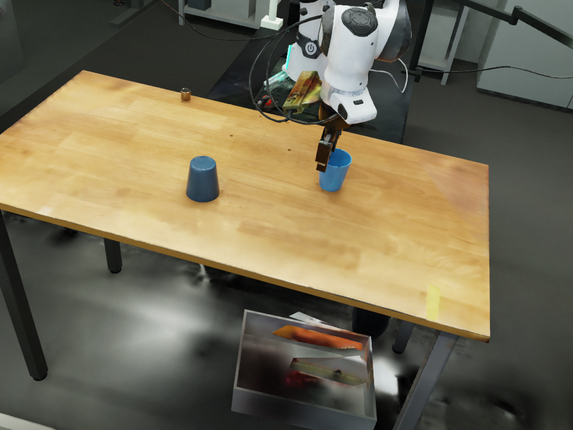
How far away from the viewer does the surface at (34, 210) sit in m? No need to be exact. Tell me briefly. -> Its depth is about 1.2 m.
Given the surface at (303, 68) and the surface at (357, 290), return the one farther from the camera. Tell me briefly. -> It's the surface at (303, 68).
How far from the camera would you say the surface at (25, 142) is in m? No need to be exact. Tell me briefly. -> Roughly 1.4 m.
